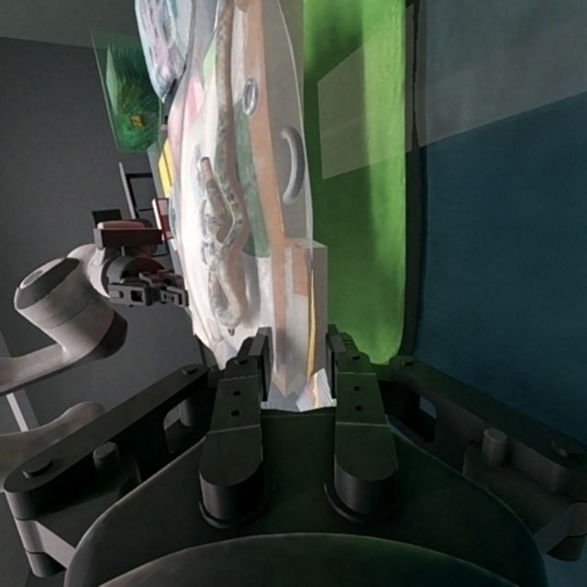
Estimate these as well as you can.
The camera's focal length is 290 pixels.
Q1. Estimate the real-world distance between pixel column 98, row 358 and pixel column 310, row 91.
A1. 54.2 centimetres

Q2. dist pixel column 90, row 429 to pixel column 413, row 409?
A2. 10.2 centimetres

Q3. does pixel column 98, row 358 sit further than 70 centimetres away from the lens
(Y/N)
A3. N

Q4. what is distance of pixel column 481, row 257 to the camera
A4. 11.9 centimetres

